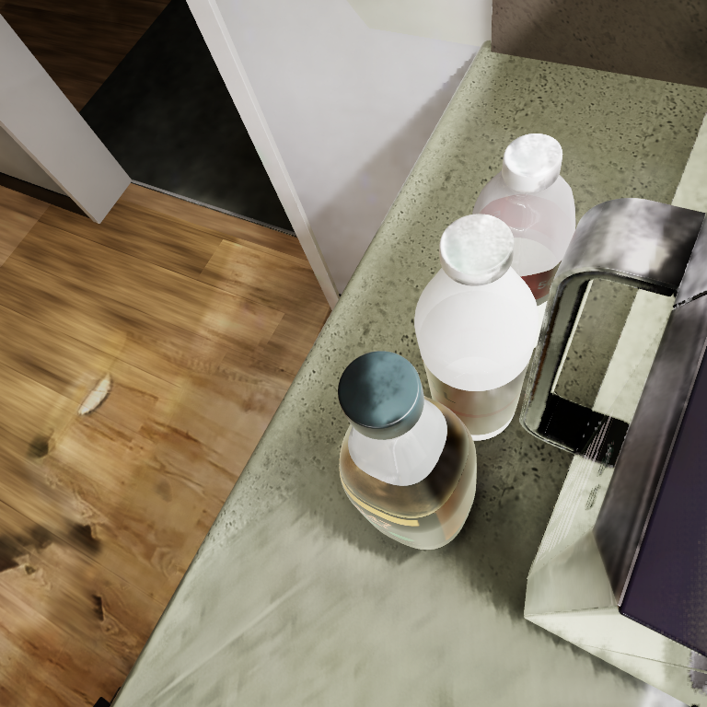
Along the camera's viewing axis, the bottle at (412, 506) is 293 mm out.
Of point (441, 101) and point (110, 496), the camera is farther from point (110, 496).
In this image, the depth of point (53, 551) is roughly 1376 mm.
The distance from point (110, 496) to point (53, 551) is 180 mm.
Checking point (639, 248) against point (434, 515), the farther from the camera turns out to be point (434, 515).
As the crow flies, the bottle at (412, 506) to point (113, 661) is 1251 mm.
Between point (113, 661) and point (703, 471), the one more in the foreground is point (703, 471).
